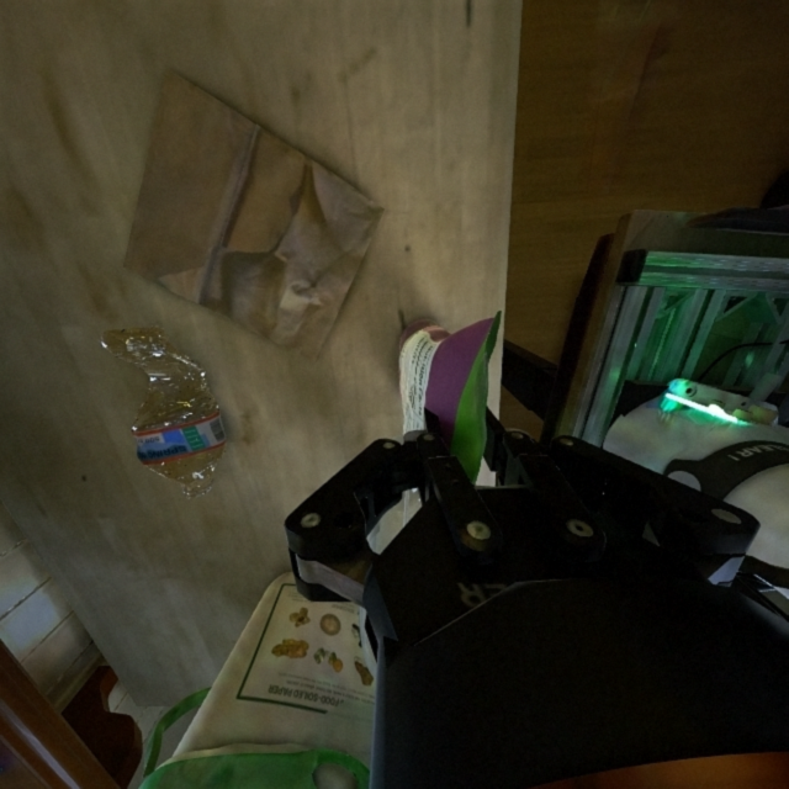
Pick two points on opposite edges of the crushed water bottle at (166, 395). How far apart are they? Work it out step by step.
Physical span: about 18.3 cm
Opposite edges: (143, 326), (199, 496)
Span in the image = sqrt((199 - 143)^2 + (496 - 326)^2) = 179 px
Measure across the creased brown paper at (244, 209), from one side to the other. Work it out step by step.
Physical span: about 16.5 cm
Opposite edges: (198, 303), (279, 139)
Span in the image = sqrt((279 - 198)^2 + (303 - 139)^2) = 183 px
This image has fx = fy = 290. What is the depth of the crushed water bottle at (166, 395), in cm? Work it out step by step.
Distance from the camera = focal length * physical span / span in the image = 290 * 18.3 / 179 = 29.6 cm
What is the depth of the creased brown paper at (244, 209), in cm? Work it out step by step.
Distance from the camera = focal length * physical span / span in the image = 290 * 16.5 / 183 = 26.1 cm
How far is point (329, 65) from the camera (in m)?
0.230
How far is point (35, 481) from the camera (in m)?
0.370
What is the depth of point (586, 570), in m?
0.069
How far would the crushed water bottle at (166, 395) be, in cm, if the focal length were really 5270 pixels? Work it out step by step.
Distance from the camera = focal length * physical span / span in the image = 5270 * 18.3 / 179 = 538.8 cm
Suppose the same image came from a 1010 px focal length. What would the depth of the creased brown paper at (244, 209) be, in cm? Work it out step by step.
Distance from the camera = focal length * physical span / span in the image = 1010 * 16.5 / 183 = 91.1 cm
